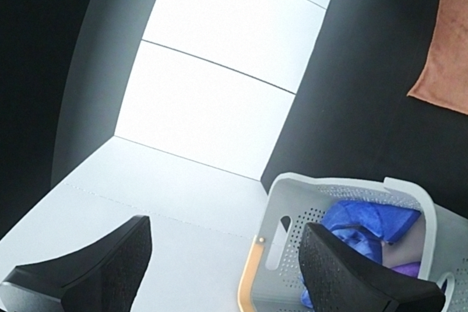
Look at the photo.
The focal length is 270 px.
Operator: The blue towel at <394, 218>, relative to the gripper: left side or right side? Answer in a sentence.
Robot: Aligning the TCP with the blue towel at <394, 218> requires a shift to the right.
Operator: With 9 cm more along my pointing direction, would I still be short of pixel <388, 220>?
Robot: Yes
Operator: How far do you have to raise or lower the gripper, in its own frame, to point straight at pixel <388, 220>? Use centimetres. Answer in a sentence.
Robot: For the arm to point straight at pixel <388, 220>, its up/down shift in the tool frame is 13.2 cm down.
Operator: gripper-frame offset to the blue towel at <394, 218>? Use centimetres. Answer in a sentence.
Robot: The TCP reaches the blue towel at <394, 218> after a tool-frame translation of 25.2 cm right, 12.7 cm down and 20.2 cm forward.
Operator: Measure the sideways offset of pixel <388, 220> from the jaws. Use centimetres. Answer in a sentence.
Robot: The TCP must translate sideways to align with pixel <388, 220>, by 24.5 cm right.
